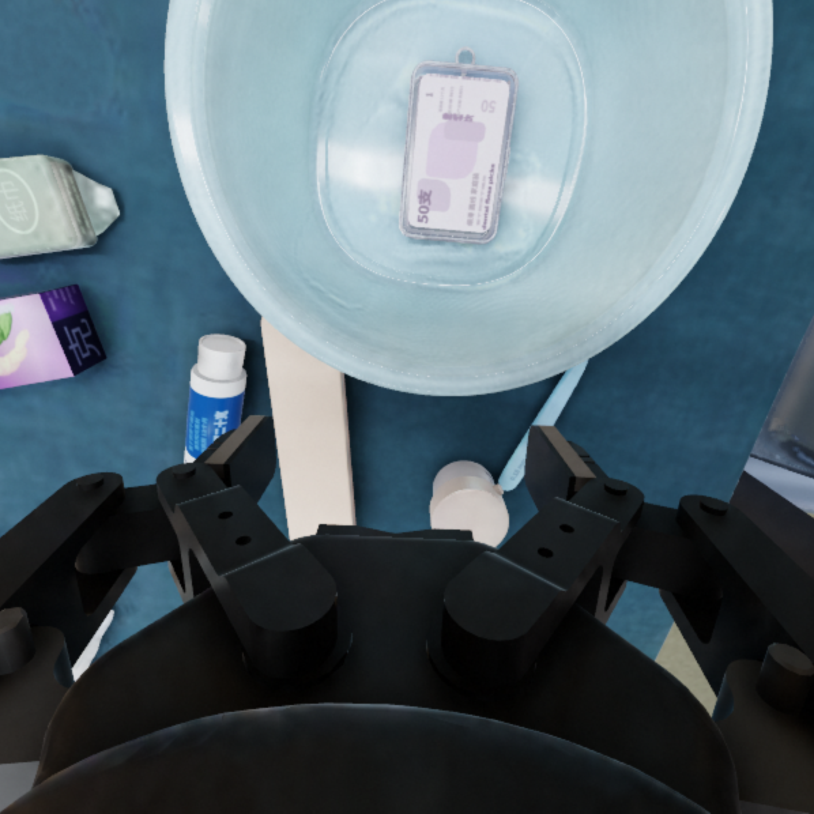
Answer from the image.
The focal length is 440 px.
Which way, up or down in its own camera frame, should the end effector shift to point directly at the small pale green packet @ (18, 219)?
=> Up
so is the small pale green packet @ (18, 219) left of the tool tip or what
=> Yes
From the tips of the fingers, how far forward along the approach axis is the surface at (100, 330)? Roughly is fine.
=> 0.16 m
